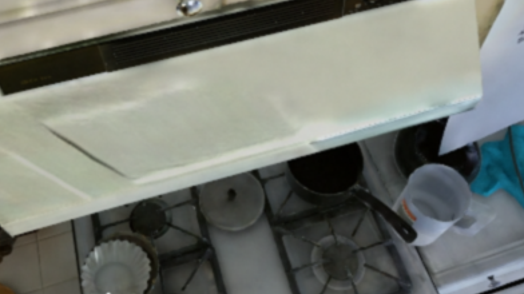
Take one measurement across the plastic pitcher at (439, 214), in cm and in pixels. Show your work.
Physical size ≈ 15.5 cm
Edge pixels: (407, 182), (458, 233)
Size in pixels = √((458 − 407)² + (233 − 182)²) = 72 px
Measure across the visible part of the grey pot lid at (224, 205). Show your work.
Physical size ≈ 15.6 cm
Edge pixels: (202, 212), (264, 195)
Size in pixels = √((264 − 202)² + (212 − 195)²) = 64 px
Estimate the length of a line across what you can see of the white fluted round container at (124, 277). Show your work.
Physical size ≈ 14.2 cm
Edge pixels: (84, 264), (149, 277)
Size in pixels = √((149 − 84)² + (277 − 264)²) = 66 px
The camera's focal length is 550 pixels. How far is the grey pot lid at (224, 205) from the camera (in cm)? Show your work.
Depth = focal length × physical size ÷ size in pixels = 550 × 15.6 ÷ 64 = 134.1 cm
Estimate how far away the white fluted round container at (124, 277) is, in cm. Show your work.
Depth = focal length × physical size ÷ size in pixels = 550 × 14.2 ÷ 66 = 118.3 cm
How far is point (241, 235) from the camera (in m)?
1.320
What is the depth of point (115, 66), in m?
0.719
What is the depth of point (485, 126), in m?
1.212
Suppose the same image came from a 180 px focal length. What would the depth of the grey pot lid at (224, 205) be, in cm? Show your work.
Depth = focal length × physical size ÷ size in pixels = 180 × 15.6 ÷ 64 = 43.9 cm
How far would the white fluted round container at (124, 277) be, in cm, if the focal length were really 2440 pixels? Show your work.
Depth = focal length × physical size ÷ size in pixels = 2440 × 14.2 ÷ 66 = 525.0 cm
